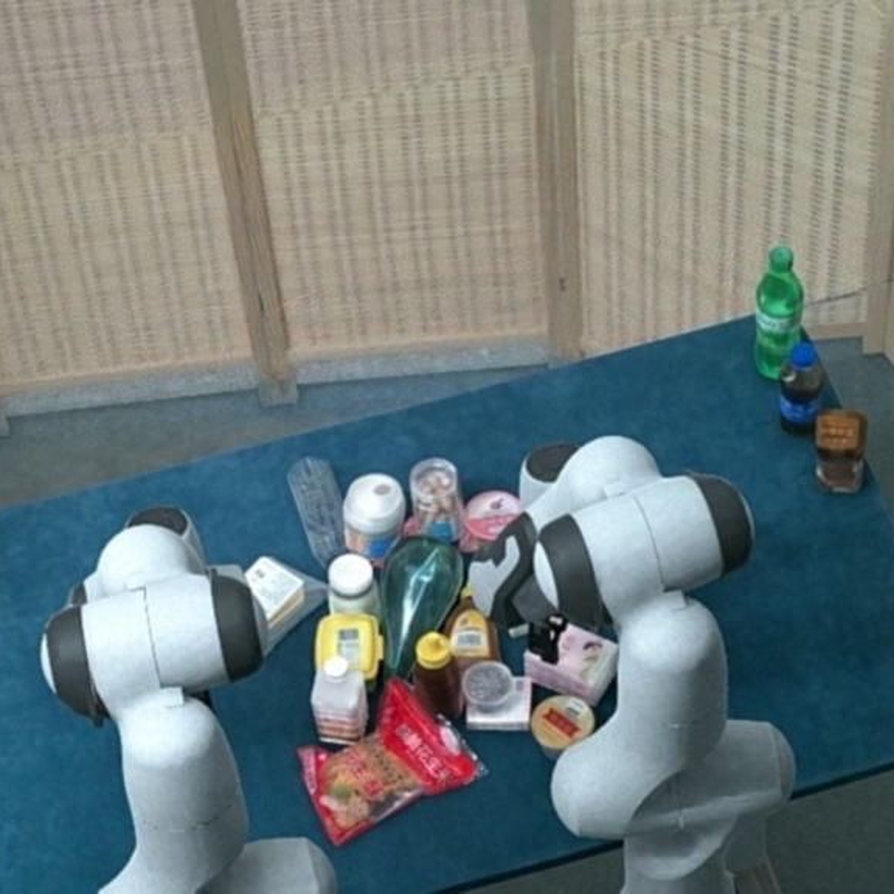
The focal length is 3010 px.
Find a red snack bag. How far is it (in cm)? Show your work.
Location: (440, 759)
Endpoints: (308, 788), (448, 721)
Apparent span = sqrt((448 - 308)**2 + (788 - 721)**2) = 155 px
Physical span ~ 18.5 cm
Depth = focal length * physical span / apparent span = 3010 * 18.5 / 155 = 359.3 cm
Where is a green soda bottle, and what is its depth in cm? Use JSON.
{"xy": [778, 312], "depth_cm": 384.9}
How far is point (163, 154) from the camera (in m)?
4.483
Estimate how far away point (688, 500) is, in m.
2.944
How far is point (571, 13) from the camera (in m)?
4.326
